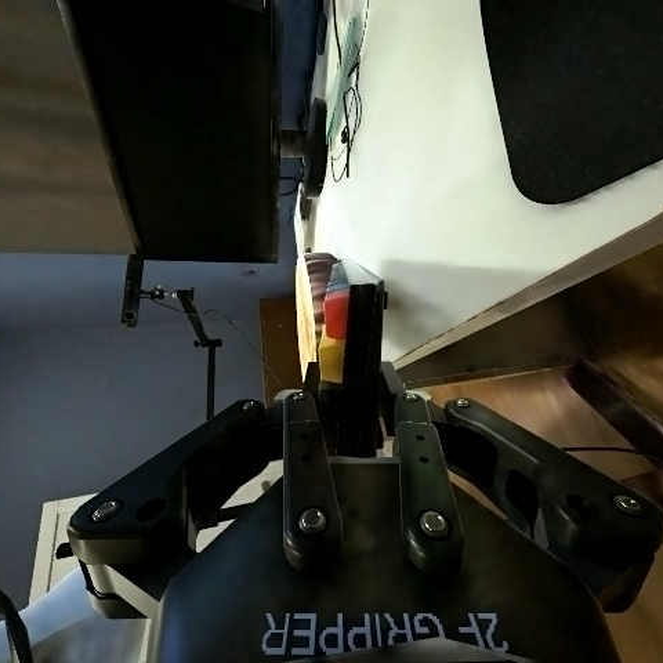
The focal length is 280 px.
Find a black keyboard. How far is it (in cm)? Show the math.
Position in the image: (348, 359)
Edges: (319, 357), (381, 359)
Size in pixels = sqrt((381 - 319)^2 + (359 - 357)^2) = 62 px
Real size ≈ 2.7 cm
Depth = focal length * real size / size in pixels = 280 * 2.7 / 62 = 12.2 cm
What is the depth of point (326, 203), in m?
0.651
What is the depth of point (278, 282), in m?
1.689
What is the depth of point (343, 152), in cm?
51.5
